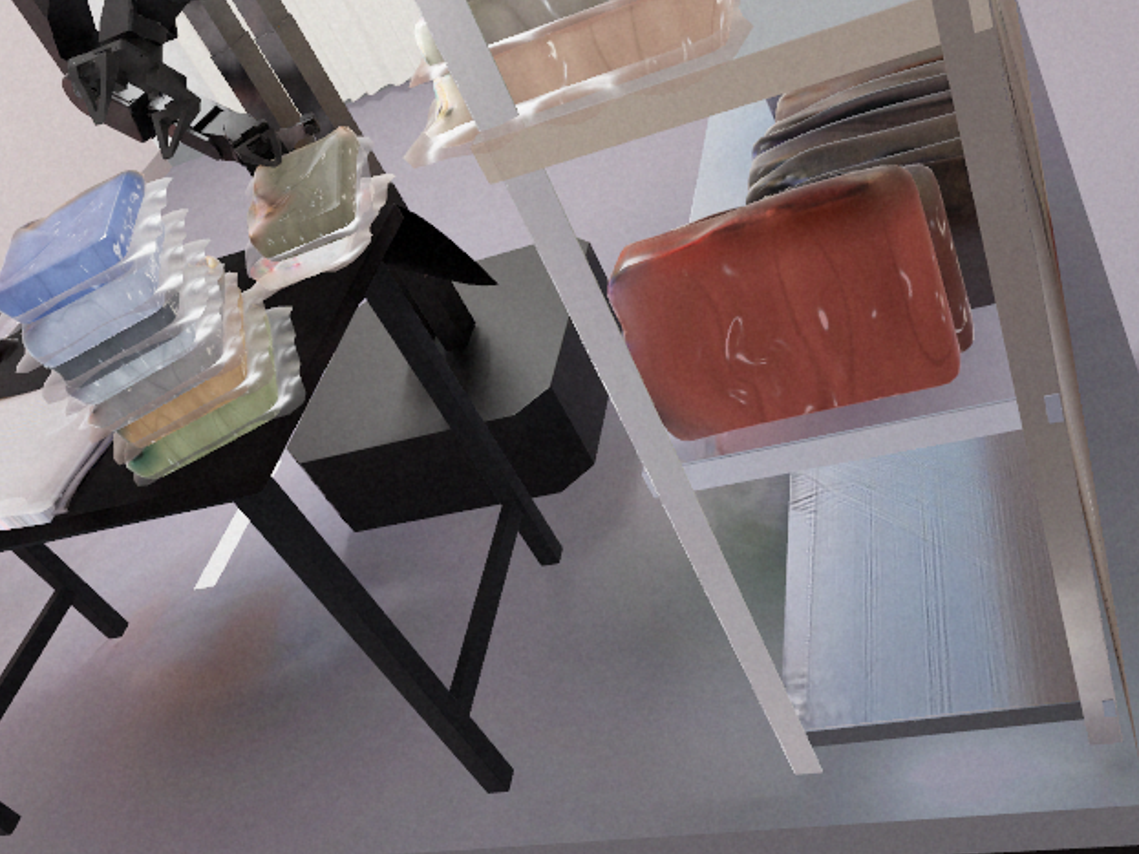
Is the bagged red-orange clothes at (715, 309)'s width under 50 cm? Yes or no?
yes

How far does the camera sit from the bagged olive garment at (335, 191)? No need to be exact.
~156 cm

Tell me the distance from the camera to the bagged red-orange clothes at (715, 309). No need to be exact.
~104 cm

